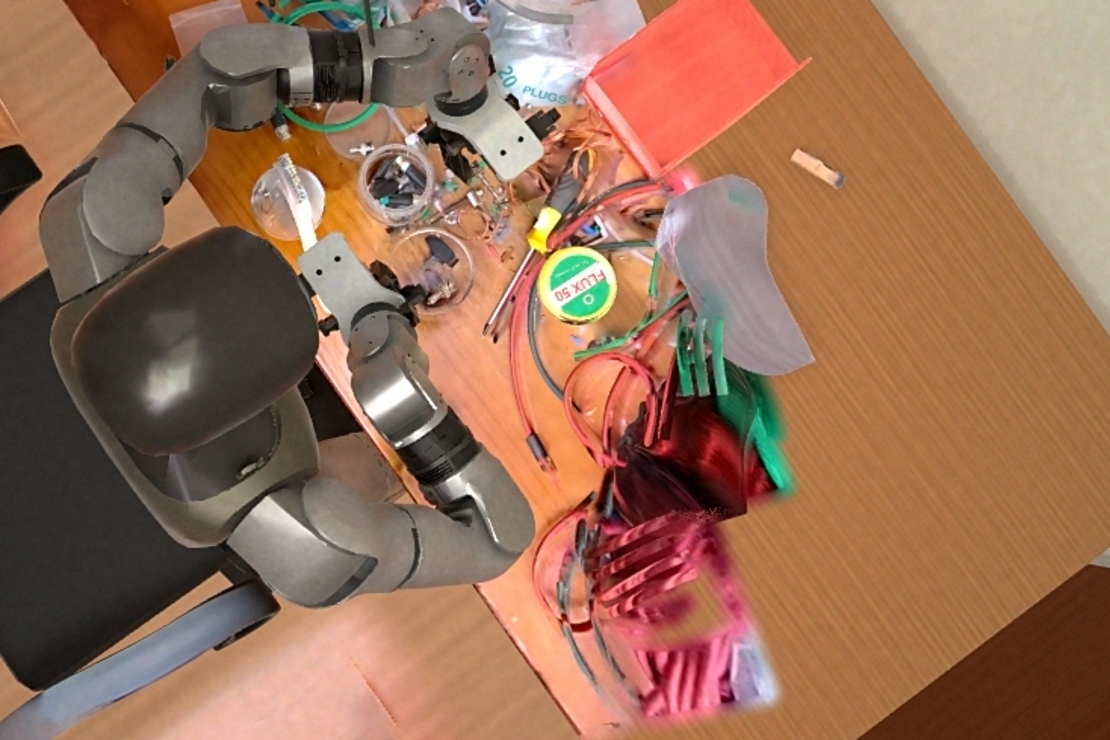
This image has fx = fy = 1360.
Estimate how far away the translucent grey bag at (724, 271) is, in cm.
129.8
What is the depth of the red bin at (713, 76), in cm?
126.6
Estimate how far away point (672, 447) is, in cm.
129.7
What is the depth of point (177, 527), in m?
0.970
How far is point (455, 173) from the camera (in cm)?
128.0
